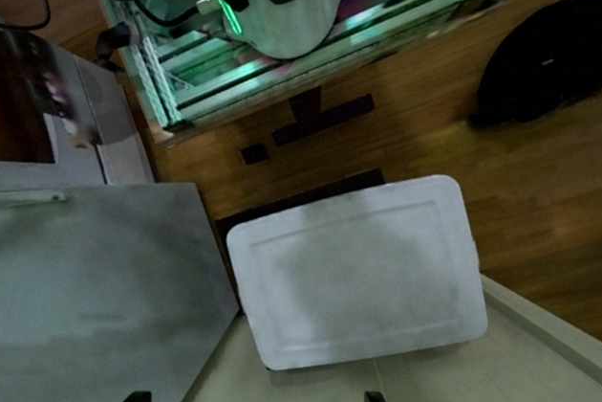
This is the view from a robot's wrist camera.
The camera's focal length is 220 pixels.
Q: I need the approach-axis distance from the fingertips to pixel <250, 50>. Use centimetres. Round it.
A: 24 centimetres.
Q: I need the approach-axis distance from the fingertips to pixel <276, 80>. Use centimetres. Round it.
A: 21 centimetres.
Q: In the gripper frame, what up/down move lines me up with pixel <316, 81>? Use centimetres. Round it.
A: 31 centimetres up.
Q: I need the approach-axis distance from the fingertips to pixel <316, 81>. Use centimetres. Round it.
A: 24 centimetres.
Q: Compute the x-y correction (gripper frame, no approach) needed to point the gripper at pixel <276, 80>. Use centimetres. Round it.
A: 1 centimetre left; 29 centimetres up.
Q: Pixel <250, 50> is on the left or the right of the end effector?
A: Left.
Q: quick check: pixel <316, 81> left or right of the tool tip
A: Right.
